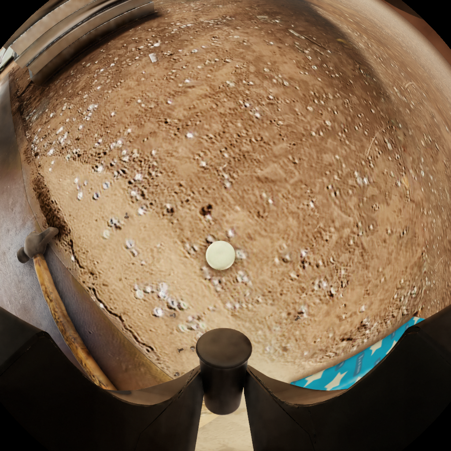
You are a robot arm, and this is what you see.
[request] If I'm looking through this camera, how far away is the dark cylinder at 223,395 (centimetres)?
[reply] The camera is 7.4cm from the dark cylinder at 223,395.
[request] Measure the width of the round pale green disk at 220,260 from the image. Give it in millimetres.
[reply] I'd estimate 35mm.
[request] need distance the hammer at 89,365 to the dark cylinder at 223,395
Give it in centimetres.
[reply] ~23.4cm
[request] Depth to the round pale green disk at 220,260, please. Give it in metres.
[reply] About 0.230m.
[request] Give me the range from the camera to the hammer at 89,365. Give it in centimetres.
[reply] I'd say 17.4cm.
